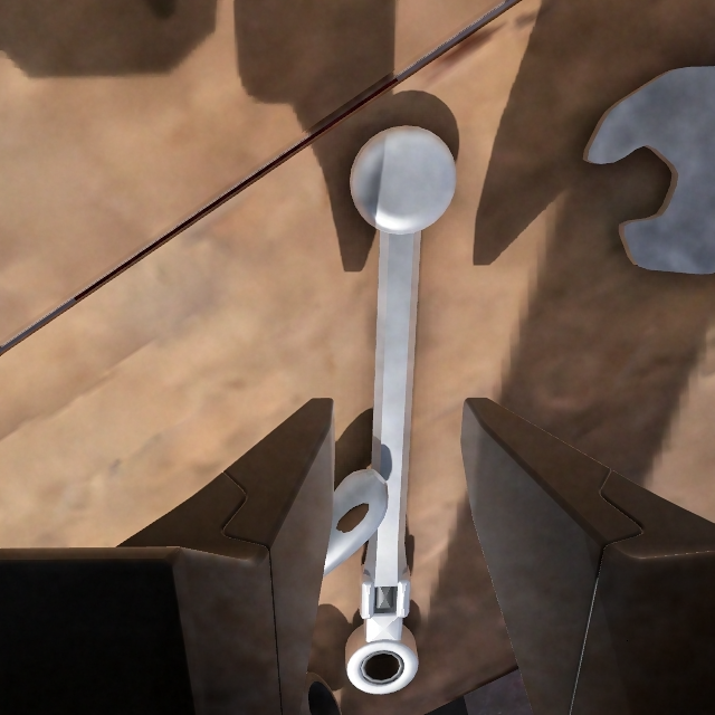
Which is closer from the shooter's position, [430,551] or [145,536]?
[145,536]

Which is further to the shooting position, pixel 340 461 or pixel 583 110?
pixel 340 461

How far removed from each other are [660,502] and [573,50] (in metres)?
0.09

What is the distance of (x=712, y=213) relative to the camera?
126 millimetres

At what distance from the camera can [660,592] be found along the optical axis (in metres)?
0.05

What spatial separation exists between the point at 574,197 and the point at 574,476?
0.239 ft

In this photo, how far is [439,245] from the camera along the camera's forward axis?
0.424 ft

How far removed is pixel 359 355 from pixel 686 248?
0.07 m

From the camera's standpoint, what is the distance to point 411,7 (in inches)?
4.49

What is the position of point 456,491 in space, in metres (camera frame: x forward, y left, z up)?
(0.150, -0.024, -0.033)

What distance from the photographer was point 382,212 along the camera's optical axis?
0.12 meters

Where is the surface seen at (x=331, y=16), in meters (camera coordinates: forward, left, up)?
(0.114, 0.005, 0.064)

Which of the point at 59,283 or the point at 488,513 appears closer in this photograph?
the point at 488,513

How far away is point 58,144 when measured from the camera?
0.12 metres

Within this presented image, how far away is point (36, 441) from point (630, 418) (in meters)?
0.14

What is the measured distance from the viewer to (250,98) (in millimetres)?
118

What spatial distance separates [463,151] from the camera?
123mm
